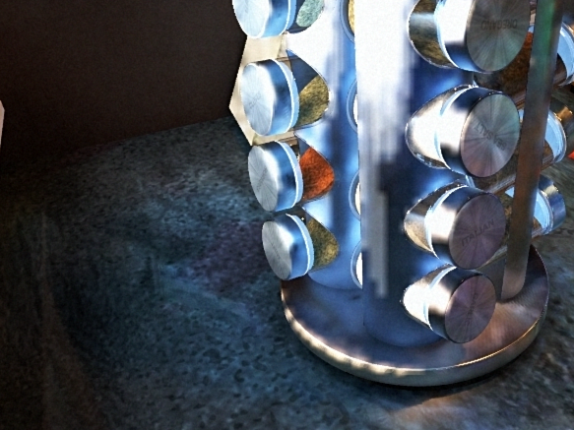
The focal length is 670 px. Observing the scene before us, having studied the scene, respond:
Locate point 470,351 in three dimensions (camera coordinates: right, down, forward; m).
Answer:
(0.116, 0.086, 0.417)

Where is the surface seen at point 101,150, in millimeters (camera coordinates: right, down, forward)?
(-206, -72, 753)

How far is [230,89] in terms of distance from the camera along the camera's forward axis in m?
0.78

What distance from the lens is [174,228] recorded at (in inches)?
24.08

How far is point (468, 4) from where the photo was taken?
10.94 inches

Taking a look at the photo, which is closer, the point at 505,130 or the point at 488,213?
the point at 505,130

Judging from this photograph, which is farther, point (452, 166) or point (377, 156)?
point (377, 156)

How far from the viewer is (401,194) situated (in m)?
0.36

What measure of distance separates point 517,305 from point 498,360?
0.151 ft

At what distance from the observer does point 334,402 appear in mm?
430

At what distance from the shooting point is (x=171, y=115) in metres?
0.77

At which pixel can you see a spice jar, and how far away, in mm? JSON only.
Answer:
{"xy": [458, 8], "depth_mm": 282}

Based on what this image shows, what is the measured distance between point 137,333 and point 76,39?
35.0 centimetres

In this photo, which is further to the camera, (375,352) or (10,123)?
(10,123)

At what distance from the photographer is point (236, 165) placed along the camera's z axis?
2.276 ft

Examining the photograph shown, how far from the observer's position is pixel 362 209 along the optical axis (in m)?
0.39

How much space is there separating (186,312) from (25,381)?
0.397 ft

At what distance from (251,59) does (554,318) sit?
415 millimetres
